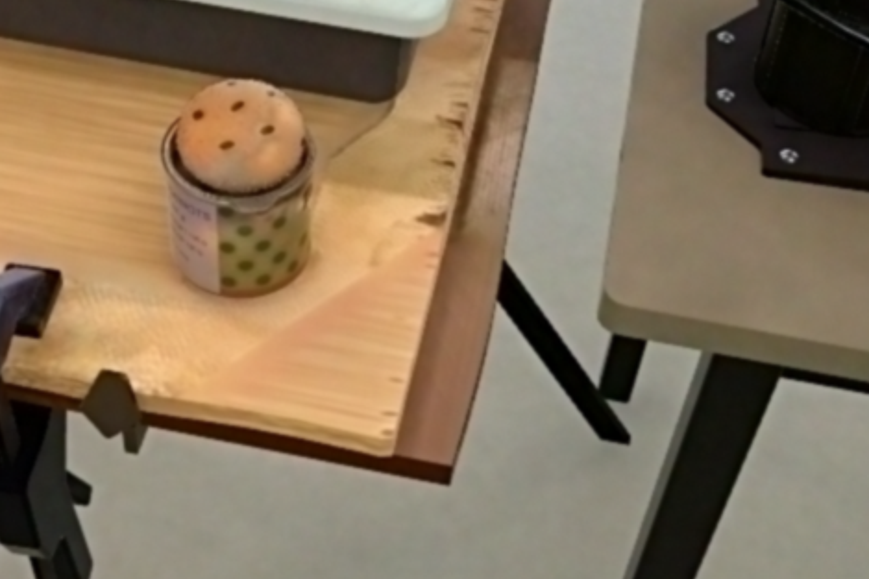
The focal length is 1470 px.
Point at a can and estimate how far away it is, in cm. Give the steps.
Location: (228, 252)
Opposite edges: (170, 235), (312, 232)
Apparent span = √((312 − 170)² + (235 − 232)²) = 142 px
Physical span ≈ 6.1 cm
Distance from the camera = focal length × physical span ÷ apparent span = 1470 × 6.1 ÷ 142 = 63.1 cm
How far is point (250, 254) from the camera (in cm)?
62.1
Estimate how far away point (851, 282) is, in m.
0.701
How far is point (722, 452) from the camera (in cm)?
78.5
